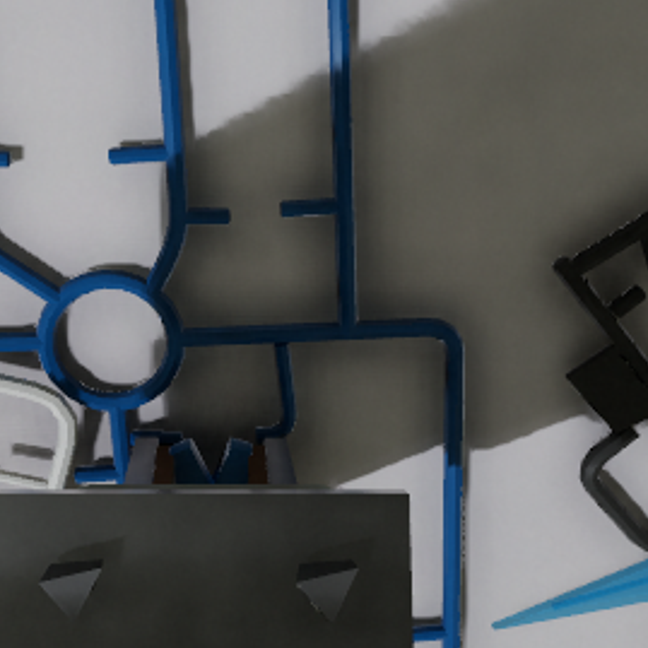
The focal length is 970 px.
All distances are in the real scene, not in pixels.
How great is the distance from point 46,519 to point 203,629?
0.040ft

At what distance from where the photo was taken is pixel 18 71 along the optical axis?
0.145 metres

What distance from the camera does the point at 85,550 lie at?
0.063 meters

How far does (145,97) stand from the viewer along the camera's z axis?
0.149 m

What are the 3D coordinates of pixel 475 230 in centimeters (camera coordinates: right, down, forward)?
(2.4, -1.6, 16.3)

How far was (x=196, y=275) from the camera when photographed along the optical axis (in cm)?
16.1

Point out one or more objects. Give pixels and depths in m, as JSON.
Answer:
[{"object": "dark grey runner", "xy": [622, 391], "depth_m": 0.173}]

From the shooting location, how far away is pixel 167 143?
149 millimetres

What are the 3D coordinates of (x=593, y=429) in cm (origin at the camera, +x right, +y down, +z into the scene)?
(4.6, 1.8, 18.0)

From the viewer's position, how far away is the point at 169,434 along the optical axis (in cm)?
16.9

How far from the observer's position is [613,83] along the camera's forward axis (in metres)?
0.156

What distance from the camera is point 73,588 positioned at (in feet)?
0.200
